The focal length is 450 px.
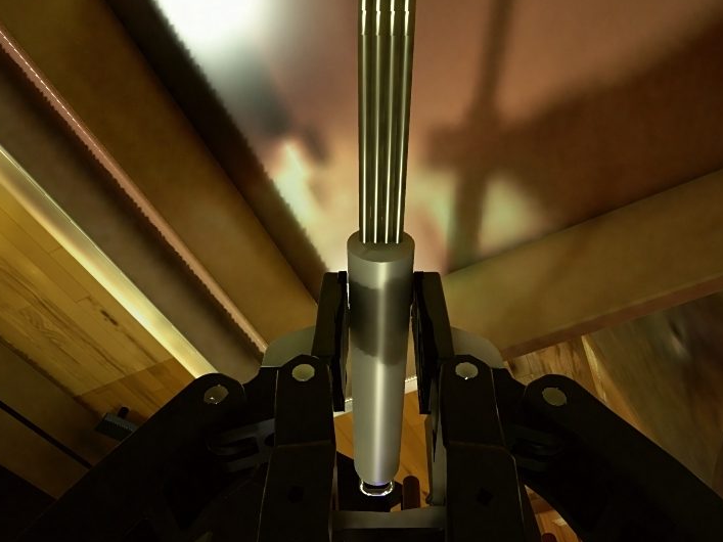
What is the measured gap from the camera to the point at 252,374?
26.3 cm

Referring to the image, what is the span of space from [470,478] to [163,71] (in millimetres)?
279

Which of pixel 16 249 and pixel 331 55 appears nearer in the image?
pixel 331 55

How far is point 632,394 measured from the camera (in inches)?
32.99

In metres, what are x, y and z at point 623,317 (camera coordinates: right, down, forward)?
(0.149, 0.026, 0.253)

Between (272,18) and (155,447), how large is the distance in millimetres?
240

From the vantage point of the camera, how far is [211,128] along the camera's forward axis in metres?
0.28

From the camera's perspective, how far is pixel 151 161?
0.23 m

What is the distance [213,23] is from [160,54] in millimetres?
38

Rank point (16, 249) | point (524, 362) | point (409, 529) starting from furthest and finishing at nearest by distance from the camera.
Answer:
point (524, 362) → point (16, 249) → point (409, 529)

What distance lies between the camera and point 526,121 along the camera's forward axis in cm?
28.1

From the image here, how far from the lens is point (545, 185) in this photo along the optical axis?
0.30m

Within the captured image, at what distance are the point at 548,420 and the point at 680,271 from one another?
0.705ft

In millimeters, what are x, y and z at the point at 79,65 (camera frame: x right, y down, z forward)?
(-128, -93, 204)

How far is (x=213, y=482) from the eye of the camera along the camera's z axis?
10.3 centimetres

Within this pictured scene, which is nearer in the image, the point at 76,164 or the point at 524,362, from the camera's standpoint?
the point at 76,164

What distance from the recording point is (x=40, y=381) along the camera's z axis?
1.39 m
